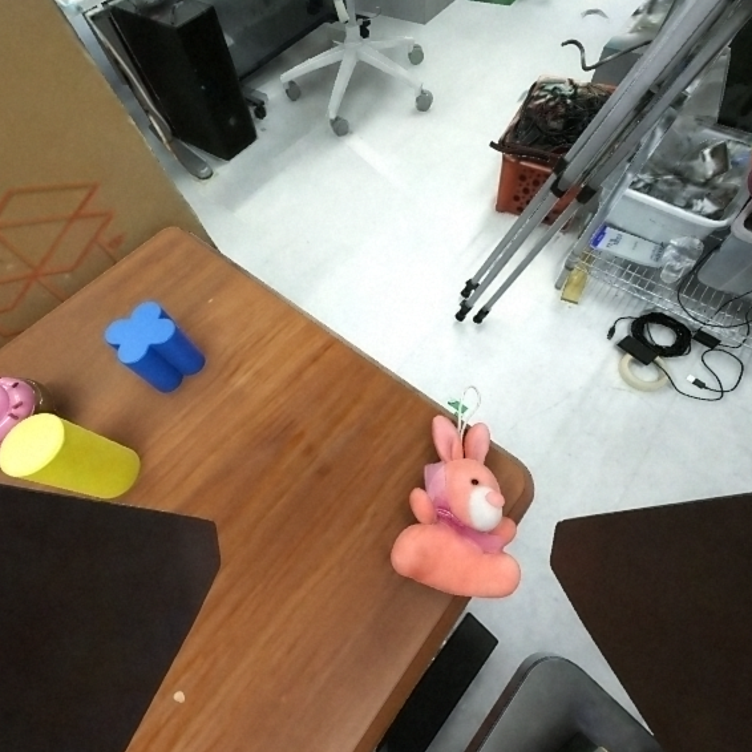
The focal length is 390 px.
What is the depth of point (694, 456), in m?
0.92
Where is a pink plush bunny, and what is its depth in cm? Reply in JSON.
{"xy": [451, 560], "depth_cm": 16.8}
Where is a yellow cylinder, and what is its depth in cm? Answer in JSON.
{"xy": [48, 439], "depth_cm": 17.8}
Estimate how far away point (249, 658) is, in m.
0.18
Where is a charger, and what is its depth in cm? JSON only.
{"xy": [629, 343], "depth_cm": 102.6}
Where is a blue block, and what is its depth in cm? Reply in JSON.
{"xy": [173, 359], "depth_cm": 23.8}
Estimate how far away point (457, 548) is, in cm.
17.1
